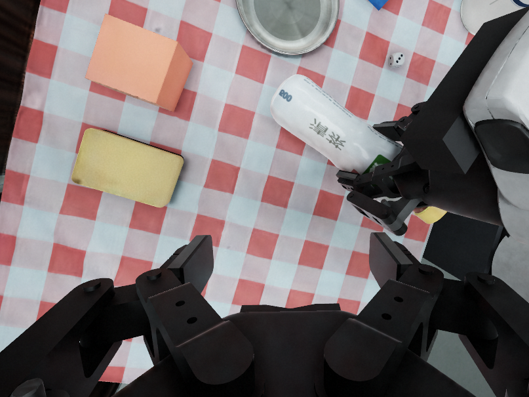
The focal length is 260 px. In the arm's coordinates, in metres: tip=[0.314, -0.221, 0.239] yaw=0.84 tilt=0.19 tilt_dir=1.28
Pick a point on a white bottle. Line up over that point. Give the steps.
White bottle: pixel (330, 136)
Going straight down, the gripper lands at: (263, 188)
Offset right in the image ≈ 0.063 m
Offset up in the image ≈ 0.067 m
Image right, in the arm's axes = (cos(yaw), sin(yaw)) = (cos(0.84), sin(0.84)) = (0.667, 0.745)
Image up, in the arm's axes = (-sin(yaw), cos(yaw)) = (-0.745, 0.667)
Move = offset right × image right + offset up × image up = 0.063 × (0.667, 0.745) + 0.067 × (-0.745, 0.667) = (-0.008, 0.092) m
New position = tip + move = (0.314, -0.221) + (-0.008, 0.092) = (0.306, -0.129) m
Distance to move = √((-0.008)² + 0.092²) = 0.092 m
Lined up before the move (within 0.02 m)? 0.092 ≥ 0.02, so no
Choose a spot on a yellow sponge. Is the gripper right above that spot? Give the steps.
Yellow sponge: pixel (117, 172)
Going straight down, the gripper lands at: (263, 188)
Offset right in the image ≈ -0.177 m
Offset up in the image ≈ 0.029 m
Image right, in the arm's axes = (cos(yaw), sin(yaw)) = (cos(0.84), sin(0.84)) = (0.667, 0.745)
Image up, in the arm's axes = (-sin(yaw), cos(yaw)) = (-0.745, 0.667)
Move = offset right × image right + offset up × image up = -0.177 × (0.667, 0.745) + 0.029 × (-0.745, 0.667) = (-0.140, -0.113) m
New position = tip + move = (0.314, -0.221) + (-0.140, -0.113) = (0.174, -0.334) m
Distance to move = √((-0.140)² + (-0.113)²) = 0.180 m
Lined up (within 0.02 m)? 0.180 ≥ 0.02, so no
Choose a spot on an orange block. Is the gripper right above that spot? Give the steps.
Orange block: pixel (129, 56)
Going straight down, the gripper lands at: (263, 188)
Offset right in the image ≈ -0.140 m
Offset up in the image ≈ 0.152 m
Image right, in the arm's axes = (cos(yaw), sin(yaw)) = (cos(0.84), sin(0.84)) = (0.667, 0.745)
Image up, in the arm's axes = (-sin(yaw), cos(yaw)) = (-0.745, 0.667)
Move = offset right × image right + offset up × image up = -0.140 × (0.667, 0.745) + 0.152 × (-0.745, 0.667) = (-0.207, -0.003) m
New position = tip + move = (0.314, -0.221) + (-0.207, -0.003) = (0.107, -0.224) m
Distance to move = √((-0.207)² + (-0.003)²) = 0.207 m
Lined up (within 0.02 m)? 0.207 ≥ 0.02, so no
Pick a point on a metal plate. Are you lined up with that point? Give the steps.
Metal plate: pixel (300, 19)
Going straight down, the gripper lands at: (263, 188)
Offset right in the image ≈ 0.055 m
Offset up in the image ≈ 0.234 m
Image right, in the arm's axes = (cos(yaw), sin(yaw)) = (cos(0.84), sin(0.84)) = (0.667, 0.745)
Image up, in the arm's axes = (-sin(yaw), cos(yaw)) = (-0.745, 0.667)
Move = offset right × image right + offset up × image up = 0.055 × (0.667, 0.745) + 0.234 × (-0.745, 0.667) = (-0.138, 0.197) m
New position = tip + move = (0.314, -0.221) + (-0.138, 0.197) = (0.176, -0.024) m
Distance to move = √((-0.138)² + 0.197²) = 0.241 m
Lined up (within 0.02 m)? 0.241 ≥ 0.02, so no
